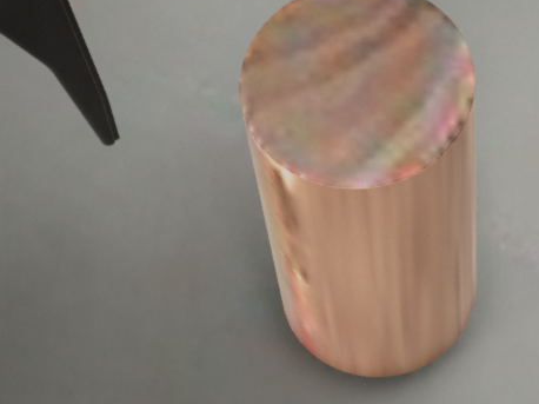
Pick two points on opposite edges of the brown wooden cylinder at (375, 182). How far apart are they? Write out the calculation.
Real size: about 4.3 cm
Endpoints: (257, 183), (475, 182)
Size in the image = sqrt((475 - 257)^2 + (183 - 182)^2) = 218 px
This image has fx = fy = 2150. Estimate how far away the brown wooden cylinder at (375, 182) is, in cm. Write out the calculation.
Depth = focal length * real size / size in the image = 2150 * 4.3 / 218 = 42.4 cm
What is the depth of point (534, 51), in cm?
51.0
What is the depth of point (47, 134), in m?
0.506
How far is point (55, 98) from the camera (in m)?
0.510
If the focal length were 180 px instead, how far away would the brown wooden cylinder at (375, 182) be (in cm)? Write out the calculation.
Depth = focal length * real size / size in the image = 180 * 4.3 / 218 = 3.6 cm
